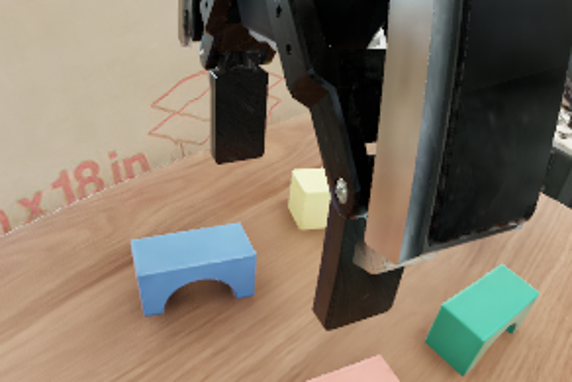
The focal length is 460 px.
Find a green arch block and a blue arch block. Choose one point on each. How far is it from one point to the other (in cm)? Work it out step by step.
Green arch block: at (473, 320), depth ≈ 20.3 cm
Blue arch block: at (155, 285), depth ≈ 22.1 cm
Offset across the image ≈ 15.3 cm
Depth offset = 22.1 - 20.3 = 1.8 cm
Distance = √(offset across the image² + depth offset²) = √(15.3² + 1.8²) = 15.4 cm
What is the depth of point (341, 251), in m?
0.10
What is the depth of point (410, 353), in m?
0.22
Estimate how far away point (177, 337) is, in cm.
22.4
